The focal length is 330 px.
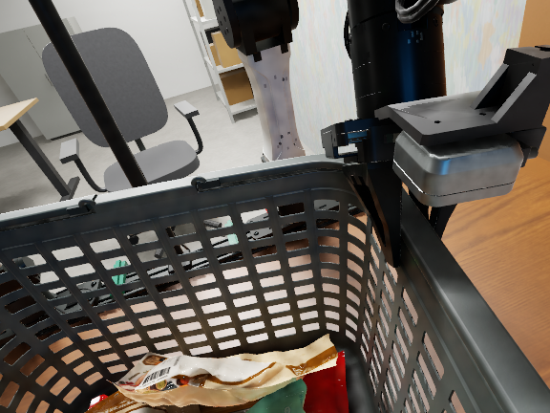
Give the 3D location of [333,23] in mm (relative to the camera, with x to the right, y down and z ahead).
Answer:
(277, -846, 1489)

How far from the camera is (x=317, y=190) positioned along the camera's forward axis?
31.0 centimetres

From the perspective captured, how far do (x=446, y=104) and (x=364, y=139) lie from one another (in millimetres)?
51

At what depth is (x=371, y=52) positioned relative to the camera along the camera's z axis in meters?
0.19

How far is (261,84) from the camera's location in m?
0.45

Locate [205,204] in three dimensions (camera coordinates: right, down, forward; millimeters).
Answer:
(-64, -2, 318)

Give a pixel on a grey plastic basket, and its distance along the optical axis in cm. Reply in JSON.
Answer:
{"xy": [460, 331], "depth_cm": 14.9}

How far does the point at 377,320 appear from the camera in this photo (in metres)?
0.30

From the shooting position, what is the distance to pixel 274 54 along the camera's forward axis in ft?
1.41

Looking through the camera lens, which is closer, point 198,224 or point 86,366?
point 198,224

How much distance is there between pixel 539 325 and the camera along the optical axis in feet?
1.32

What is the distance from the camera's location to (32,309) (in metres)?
0.37

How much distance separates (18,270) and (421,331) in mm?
369

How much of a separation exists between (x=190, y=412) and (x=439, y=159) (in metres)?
0.36

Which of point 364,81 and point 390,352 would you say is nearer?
point 364,81

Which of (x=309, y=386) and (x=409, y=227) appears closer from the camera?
(x=409, y=227)

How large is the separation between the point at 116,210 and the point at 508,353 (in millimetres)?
312

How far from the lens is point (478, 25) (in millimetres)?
770
